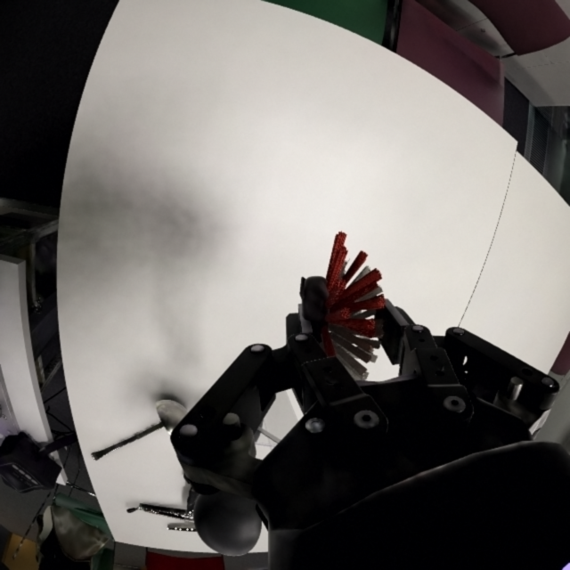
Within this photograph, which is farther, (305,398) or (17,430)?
(17,430)

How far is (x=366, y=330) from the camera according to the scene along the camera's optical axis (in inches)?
4.80

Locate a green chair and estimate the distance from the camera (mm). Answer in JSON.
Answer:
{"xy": [95, 519], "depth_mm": 968}

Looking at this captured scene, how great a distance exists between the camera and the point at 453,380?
7.8 cm

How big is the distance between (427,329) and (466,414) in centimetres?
6.2

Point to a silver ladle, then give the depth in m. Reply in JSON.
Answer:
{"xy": [173, 409], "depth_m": 0.424}

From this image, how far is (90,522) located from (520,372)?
1.924 m

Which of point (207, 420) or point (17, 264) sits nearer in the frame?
point (207, 420)

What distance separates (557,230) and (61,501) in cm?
225.3

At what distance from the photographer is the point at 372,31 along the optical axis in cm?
53.4

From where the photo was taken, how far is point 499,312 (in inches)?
22.67

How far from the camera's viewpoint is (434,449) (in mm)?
62

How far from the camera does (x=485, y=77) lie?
632 mm

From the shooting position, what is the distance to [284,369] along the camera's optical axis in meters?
0.116

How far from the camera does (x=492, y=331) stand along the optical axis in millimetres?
595

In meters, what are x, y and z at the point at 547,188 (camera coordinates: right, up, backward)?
(0.633, 0.233, -0.486)

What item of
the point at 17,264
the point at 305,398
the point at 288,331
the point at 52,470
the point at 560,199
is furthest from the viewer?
the point at 560,199

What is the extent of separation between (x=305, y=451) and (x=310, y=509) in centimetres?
1.8

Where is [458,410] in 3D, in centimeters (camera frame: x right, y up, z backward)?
(4.5, -3.2, -6.3)
